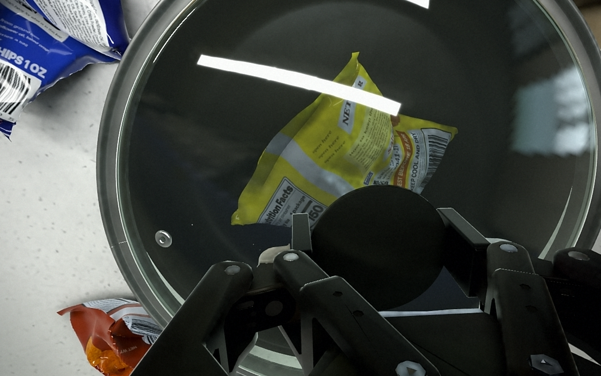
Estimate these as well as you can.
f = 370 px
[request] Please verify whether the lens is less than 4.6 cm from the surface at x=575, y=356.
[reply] Nope
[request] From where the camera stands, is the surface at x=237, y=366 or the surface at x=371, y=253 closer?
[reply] The surface at x=237, y=366
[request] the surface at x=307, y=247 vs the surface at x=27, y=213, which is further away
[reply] The surface at x=27, y=213
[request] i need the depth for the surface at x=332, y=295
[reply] Approx. 9.1 cm
